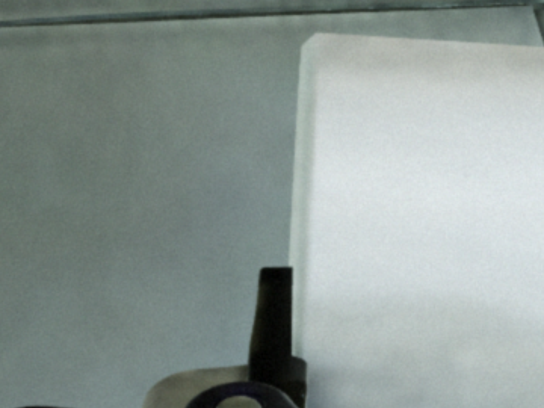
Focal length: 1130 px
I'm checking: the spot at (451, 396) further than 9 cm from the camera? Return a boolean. True
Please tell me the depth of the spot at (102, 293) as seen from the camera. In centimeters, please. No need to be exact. 41 cm
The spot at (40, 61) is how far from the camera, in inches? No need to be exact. 16 in
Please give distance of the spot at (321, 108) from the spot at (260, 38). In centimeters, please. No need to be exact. 26 cm
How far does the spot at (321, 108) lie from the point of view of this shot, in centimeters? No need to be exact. 14 cm
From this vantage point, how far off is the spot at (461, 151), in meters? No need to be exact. 0.14 m
